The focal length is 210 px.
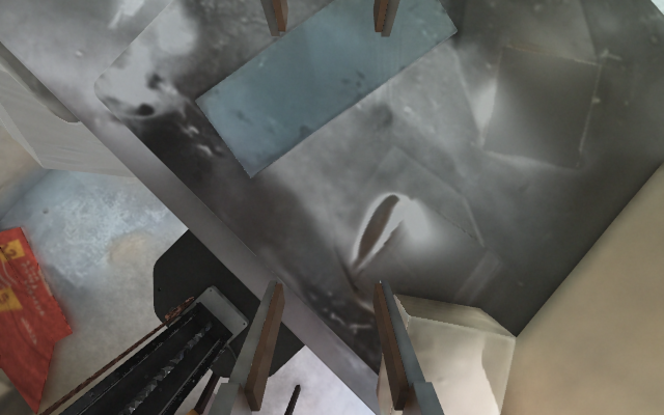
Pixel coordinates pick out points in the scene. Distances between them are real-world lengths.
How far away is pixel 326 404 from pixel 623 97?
54.34 inches

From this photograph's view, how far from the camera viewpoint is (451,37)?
165 mm

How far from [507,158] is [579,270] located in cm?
10.6

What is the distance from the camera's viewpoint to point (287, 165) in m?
0.170

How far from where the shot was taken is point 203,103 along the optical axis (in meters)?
0.165

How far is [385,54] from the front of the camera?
0.535 feet

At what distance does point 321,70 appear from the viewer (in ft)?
0.537

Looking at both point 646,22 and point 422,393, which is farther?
point 646,22

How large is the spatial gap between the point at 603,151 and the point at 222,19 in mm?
318

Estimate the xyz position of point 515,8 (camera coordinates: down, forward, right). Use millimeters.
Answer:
(-154, 164, 142)

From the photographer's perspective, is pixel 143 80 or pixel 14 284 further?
pixel 14 284

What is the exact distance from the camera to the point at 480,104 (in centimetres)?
16.7

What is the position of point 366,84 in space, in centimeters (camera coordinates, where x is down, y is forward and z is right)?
(-9.5, 16.4, 2.7)

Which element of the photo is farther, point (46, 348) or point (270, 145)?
point (46, 348)

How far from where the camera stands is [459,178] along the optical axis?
170 mm

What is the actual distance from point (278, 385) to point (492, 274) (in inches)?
48.76

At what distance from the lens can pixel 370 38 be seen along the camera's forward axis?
162 millimetres

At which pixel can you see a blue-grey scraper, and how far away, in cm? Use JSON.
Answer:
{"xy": [305, 92], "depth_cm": 16.4}
